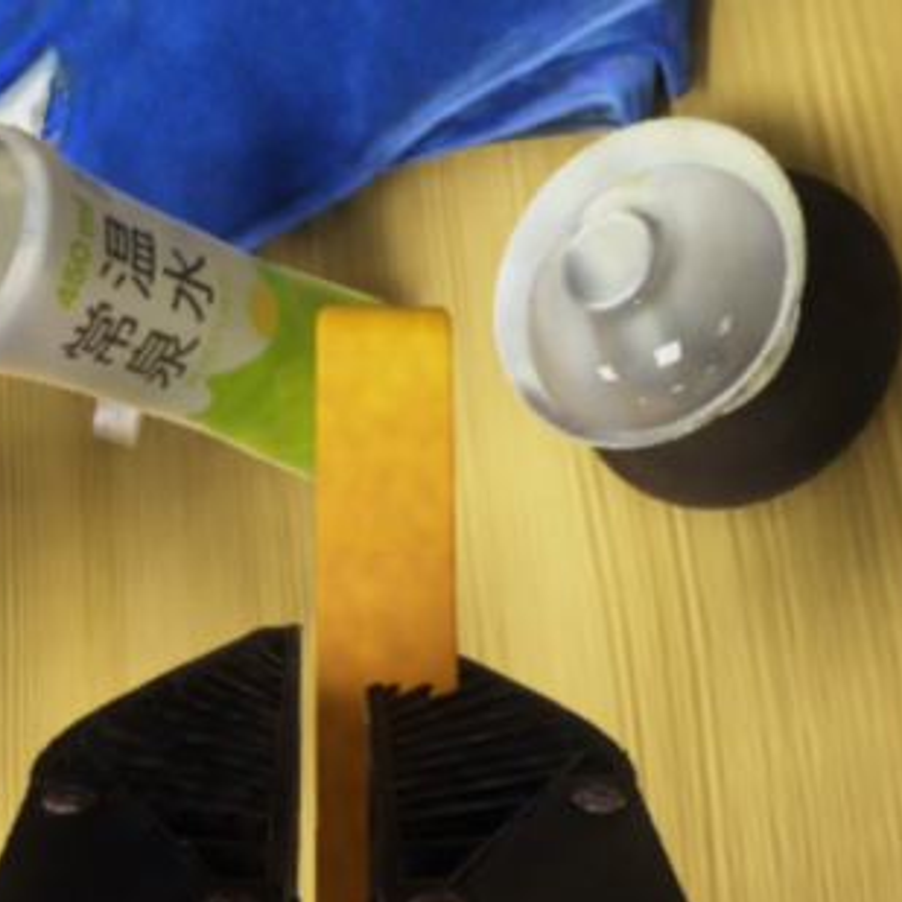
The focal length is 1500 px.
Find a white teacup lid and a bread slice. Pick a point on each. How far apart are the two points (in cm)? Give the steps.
White teacup lid: at (640, 255), depth ≈ 37.2 cm
Bread slice: at (395, 389), depth ≈ 16.7 cm
Offset in the image plane ≈ 9.0 cm
Depth offset = 37.2 - 16.7 = 20.5 cm
Straight-line distance = √(offset in the image plane² + depth offset²) = √(9.0² + 20.5²) = 22.4 cm
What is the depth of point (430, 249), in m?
0.506
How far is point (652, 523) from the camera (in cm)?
44.0
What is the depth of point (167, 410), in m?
0.433
